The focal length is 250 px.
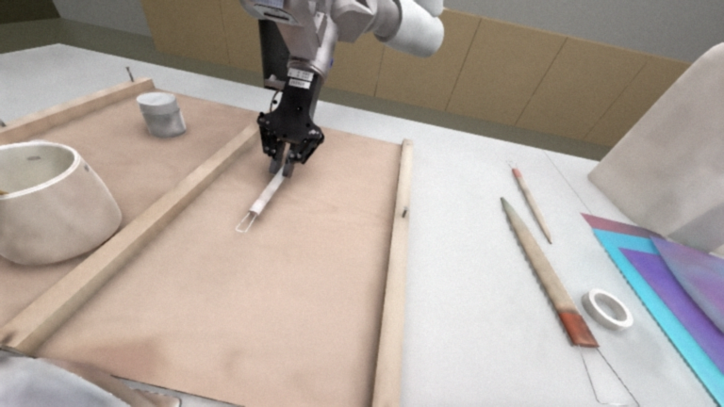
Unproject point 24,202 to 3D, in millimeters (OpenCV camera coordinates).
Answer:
(-262, -1, 197)

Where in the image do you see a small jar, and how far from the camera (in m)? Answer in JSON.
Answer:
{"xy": [167, 128], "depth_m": 0.398}

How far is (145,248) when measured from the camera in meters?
0.263

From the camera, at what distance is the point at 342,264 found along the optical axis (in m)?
0.288

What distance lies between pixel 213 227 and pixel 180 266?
55 millimetres

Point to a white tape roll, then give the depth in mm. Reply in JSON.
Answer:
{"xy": [607, 298], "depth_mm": 309}

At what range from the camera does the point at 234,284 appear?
251 mm

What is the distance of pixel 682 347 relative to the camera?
0.284 m

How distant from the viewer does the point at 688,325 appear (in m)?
0.305

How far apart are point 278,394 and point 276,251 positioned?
13.5 centimetres

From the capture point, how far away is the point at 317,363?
21.3cm

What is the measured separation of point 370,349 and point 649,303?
0.371m

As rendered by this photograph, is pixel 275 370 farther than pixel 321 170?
No

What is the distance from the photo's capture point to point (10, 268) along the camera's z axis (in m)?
0.227

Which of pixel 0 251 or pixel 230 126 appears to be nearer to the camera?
pixel 0 251

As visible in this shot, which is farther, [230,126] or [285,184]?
[230,126]

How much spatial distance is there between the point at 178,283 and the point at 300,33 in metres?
0.291

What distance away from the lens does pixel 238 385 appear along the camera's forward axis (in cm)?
19.3

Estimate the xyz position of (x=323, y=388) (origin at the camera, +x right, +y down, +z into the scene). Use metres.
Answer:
(-0.030, 0.147, 0.201)
